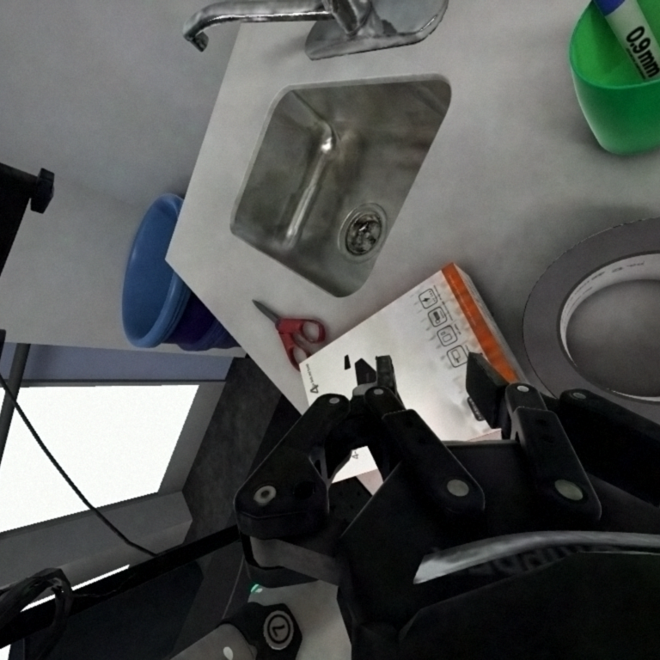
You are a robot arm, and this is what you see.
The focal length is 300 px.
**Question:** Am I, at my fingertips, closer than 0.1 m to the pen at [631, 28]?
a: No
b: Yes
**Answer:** a: No

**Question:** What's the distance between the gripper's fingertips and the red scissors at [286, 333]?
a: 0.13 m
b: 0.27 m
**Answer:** b: 0.27 m

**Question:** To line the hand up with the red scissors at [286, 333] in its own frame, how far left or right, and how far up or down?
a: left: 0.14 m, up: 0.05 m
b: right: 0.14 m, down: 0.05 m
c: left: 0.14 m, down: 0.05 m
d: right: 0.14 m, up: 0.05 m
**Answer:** c: left: 0.14 m, down: 0.05 m

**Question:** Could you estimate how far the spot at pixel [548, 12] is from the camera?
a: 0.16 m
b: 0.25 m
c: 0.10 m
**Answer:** b: 0.25 m

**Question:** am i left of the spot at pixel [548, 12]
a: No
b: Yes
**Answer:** b: Yes

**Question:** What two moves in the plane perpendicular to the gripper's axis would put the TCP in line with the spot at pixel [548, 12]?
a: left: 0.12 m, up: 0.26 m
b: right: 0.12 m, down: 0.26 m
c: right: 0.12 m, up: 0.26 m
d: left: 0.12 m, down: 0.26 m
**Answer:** c: right: 0.12 m, up: 0.26 m

